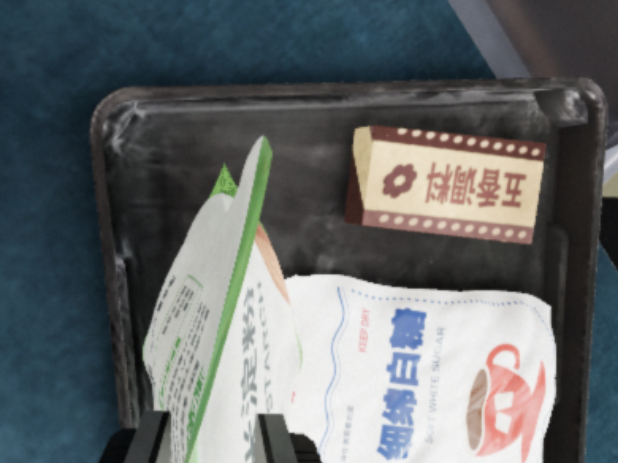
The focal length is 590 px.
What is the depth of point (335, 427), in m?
0.336
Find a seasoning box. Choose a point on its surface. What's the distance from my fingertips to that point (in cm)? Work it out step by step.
Where the fingertips would meet: pixel (212, 458), depth ≈ 14.8 cm
Seasoning box: pixel (468, 186), depth ≈ 32.1 cm
Forward = object depth − fingertip depth = 32.1 − 14.8 = 17.3 cm
Right of the fingertips ≈ 13.5 cm
Down from the fingertips ≈ -9.9 cm
Distance = √(forward² + right² + down²) = √(17.3² + 13.5² + (-9.9)²) = 24.1 cm
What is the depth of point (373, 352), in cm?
32.9
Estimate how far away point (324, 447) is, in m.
0.340
